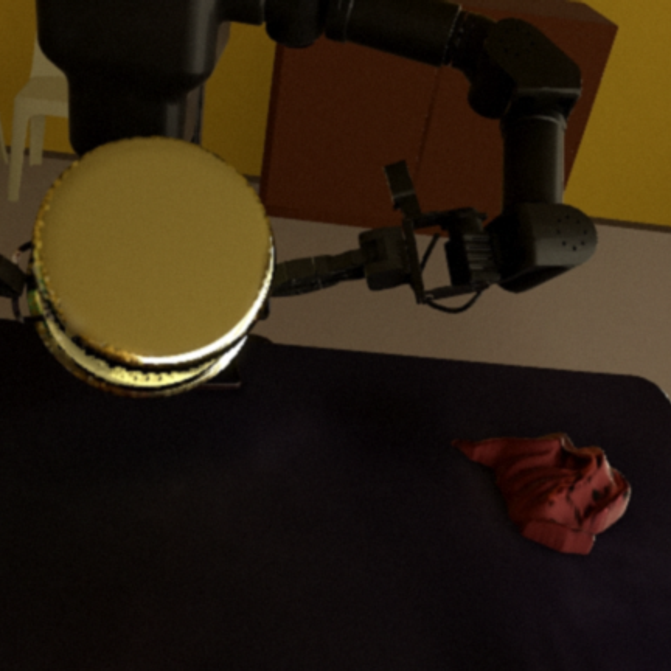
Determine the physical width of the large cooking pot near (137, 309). About 24.7 cm
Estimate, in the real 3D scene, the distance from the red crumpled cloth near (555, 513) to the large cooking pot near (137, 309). About 56.8 cm
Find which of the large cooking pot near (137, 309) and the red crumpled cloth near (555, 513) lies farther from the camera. The red crumpled cloth
